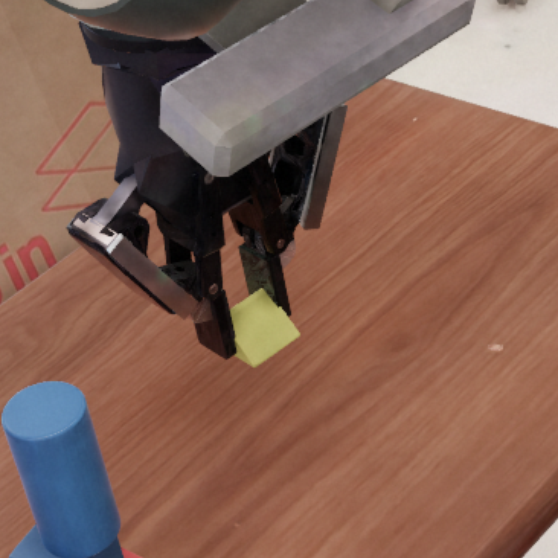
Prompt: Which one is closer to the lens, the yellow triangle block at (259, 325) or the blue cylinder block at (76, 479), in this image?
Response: The blue cylinder block.

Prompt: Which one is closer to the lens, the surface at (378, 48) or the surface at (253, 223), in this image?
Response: The surface at (378, 48).

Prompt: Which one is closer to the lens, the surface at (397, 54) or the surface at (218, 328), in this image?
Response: The surface at (397, 54).

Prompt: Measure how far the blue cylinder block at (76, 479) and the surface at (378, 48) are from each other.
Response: 18.8 cm.

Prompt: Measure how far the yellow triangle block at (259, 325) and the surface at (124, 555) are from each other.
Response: 15.3 cm.

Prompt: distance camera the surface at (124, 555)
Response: 59.8 cm.

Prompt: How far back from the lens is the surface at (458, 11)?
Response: 58.8 cm.

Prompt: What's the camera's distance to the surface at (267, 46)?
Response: 55.7 cm.

